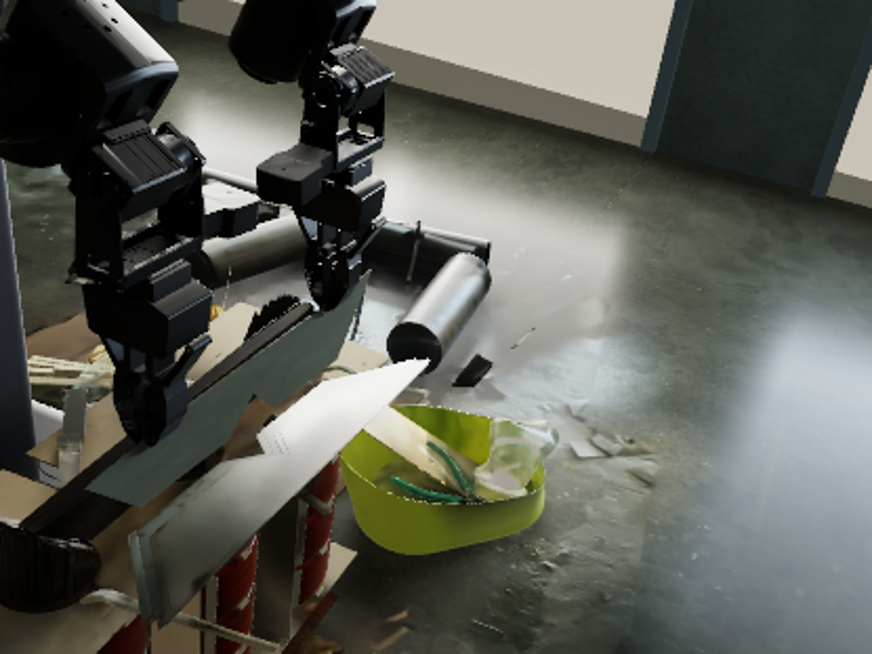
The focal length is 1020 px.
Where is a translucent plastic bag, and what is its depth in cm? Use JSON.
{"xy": [515, 461], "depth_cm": 169.4}
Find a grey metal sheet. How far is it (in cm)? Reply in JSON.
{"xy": [139, 472], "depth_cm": 87.0}
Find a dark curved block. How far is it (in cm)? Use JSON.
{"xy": [24, 562], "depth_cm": 87.4}
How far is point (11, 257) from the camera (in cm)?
110.1
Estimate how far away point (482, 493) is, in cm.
170.7
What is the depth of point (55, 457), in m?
1.05
